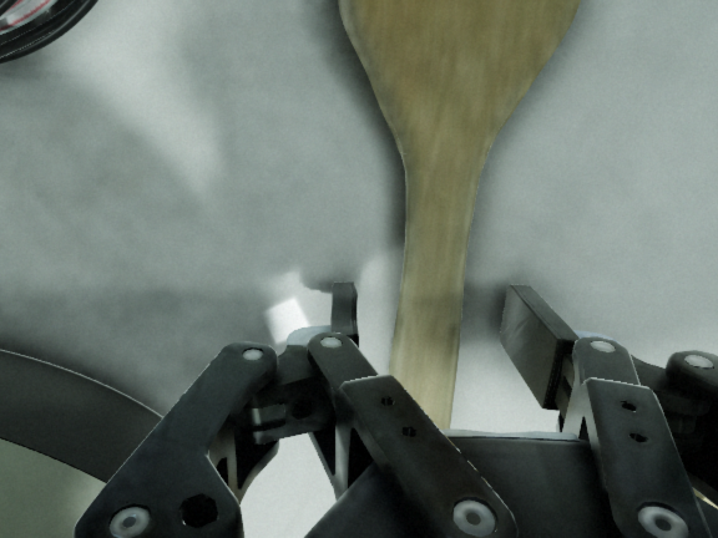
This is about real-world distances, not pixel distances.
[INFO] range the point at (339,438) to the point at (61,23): 119 millimetres
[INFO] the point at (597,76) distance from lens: 147 millimetres
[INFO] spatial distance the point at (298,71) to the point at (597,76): 83 millimetres
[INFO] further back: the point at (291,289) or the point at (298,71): the point at (291,289)
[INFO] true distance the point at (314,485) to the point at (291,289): 84 millimetres
